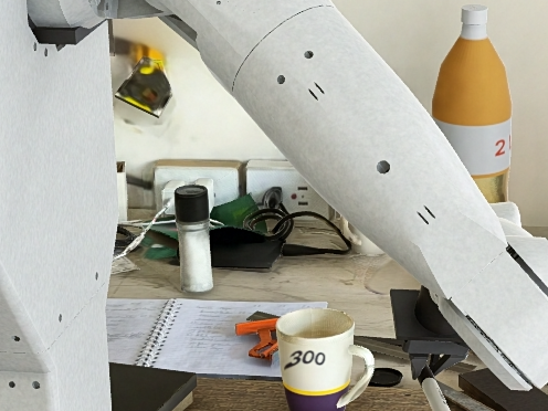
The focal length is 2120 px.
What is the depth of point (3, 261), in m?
1.748
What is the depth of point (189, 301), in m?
2.658
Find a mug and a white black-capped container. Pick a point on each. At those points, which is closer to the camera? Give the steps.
Mug: pixel (299, 333), depth ≈ 234.0 cm
White black-capped container: pixel (197, 246), depth ≈ 269.3 cm
Comparison: 234.0 < 269.3
Closer: mug
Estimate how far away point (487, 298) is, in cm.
165.8
